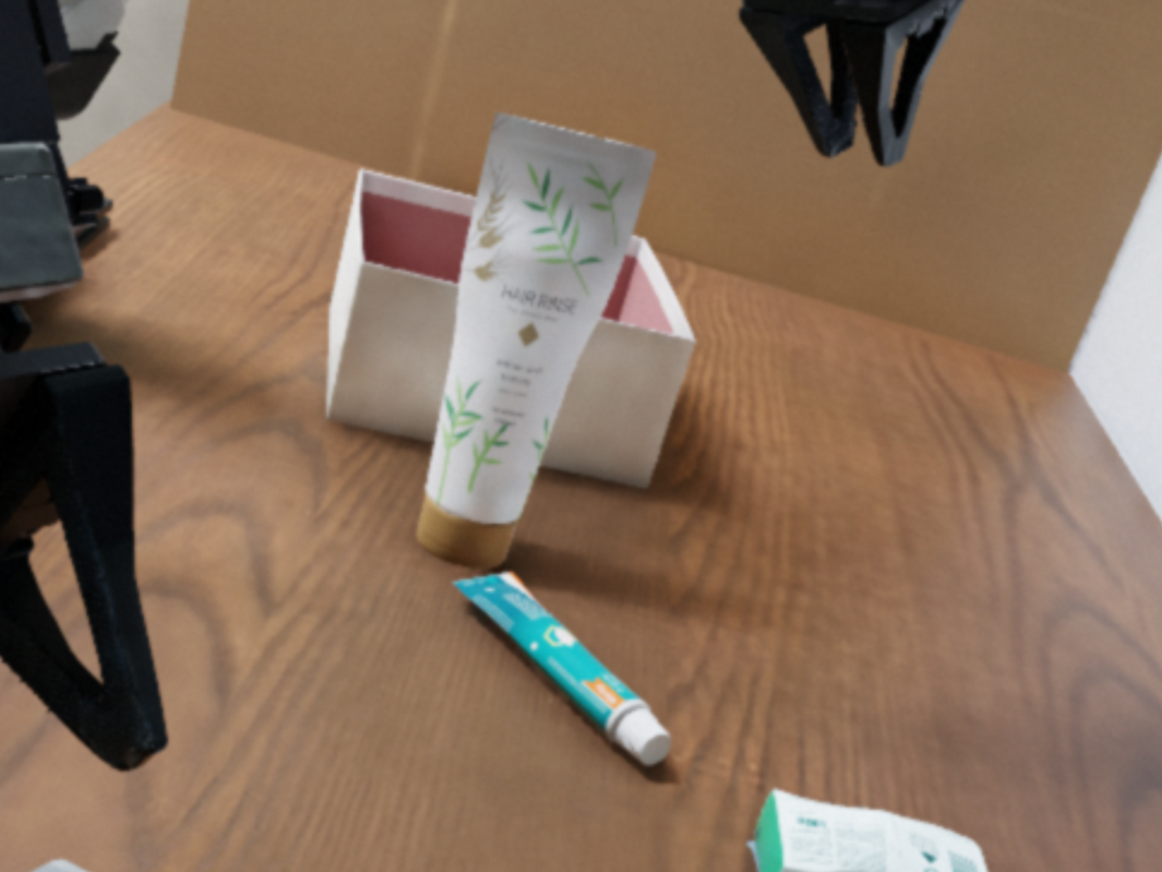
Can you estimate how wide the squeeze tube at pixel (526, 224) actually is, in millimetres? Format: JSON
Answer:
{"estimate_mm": 62}
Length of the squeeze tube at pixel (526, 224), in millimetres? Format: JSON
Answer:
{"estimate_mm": 185}
